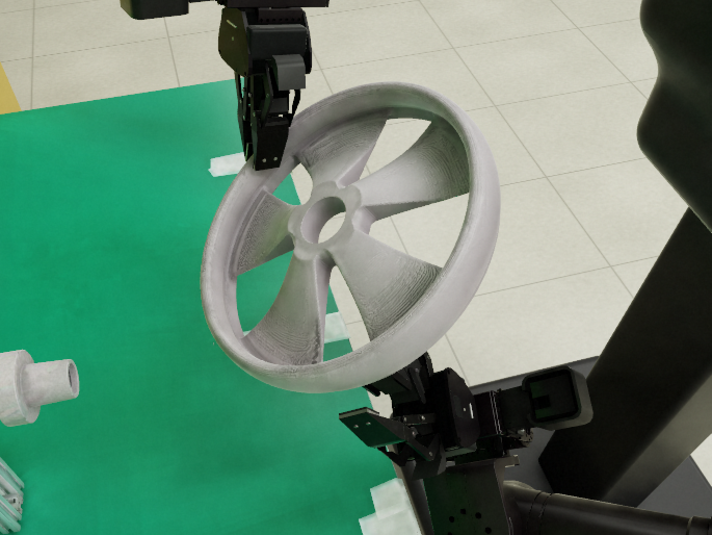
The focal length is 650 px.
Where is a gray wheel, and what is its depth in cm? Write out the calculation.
Pixel: (388, 309)
Edge pixels: (227, 356), (477, 126)
Size in the image = sqrt((477 - 227)**2 + (356 - 126)**2) = 340 px
Physical size ~ 27.7 cm
Distance = focal length * physical size / size in the image = 650 * 27.7 / 340 = 53.0 cm
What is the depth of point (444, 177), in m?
0.544
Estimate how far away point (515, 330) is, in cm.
193.1
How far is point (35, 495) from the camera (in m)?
0.790
